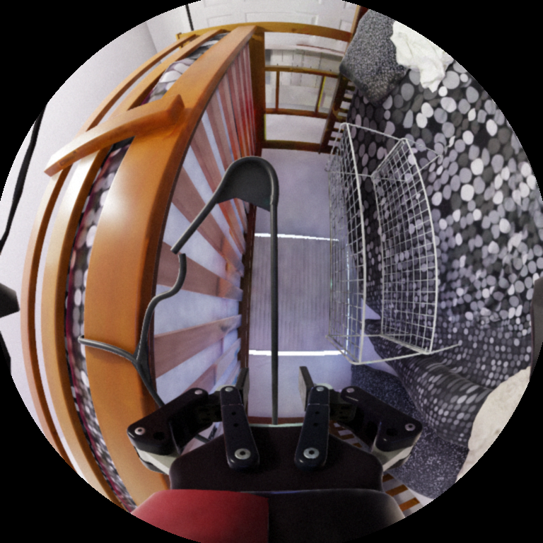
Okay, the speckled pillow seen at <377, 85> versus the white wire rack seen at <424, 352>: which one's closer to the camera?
The white wire rack.
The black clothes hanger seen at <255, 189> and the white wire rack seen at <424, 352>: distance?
46.8 cm.
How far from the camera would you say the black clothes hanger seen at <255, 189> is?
14.0 cm.
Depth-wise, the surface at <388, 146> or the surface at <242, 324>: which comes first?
The surface at <388, 146>.
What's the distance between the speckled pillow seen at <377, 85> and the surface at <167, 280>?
101.1 cm.
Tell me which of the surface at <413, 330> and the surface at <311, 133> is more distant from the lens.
The surface at <311, 133>.
